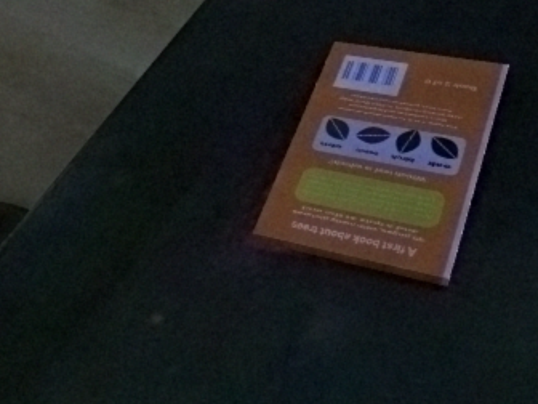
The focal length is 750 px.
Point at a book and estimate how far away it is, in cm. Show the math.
Pixel: (409, 111)
Endpoints: (296, 129), (476, 179)
Span in pixels = √((476 - 296)² + (179 - 129)²) = 187 px
Real span ≈ 13.1 cm
Distance from the camera = focal length · real span / span in pixels = 750 · 13.1 / 187 = 52.5 cm
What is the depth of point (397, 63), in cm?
56.7
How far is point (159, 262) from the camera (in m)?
0.523
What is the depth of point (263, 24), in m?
0.631
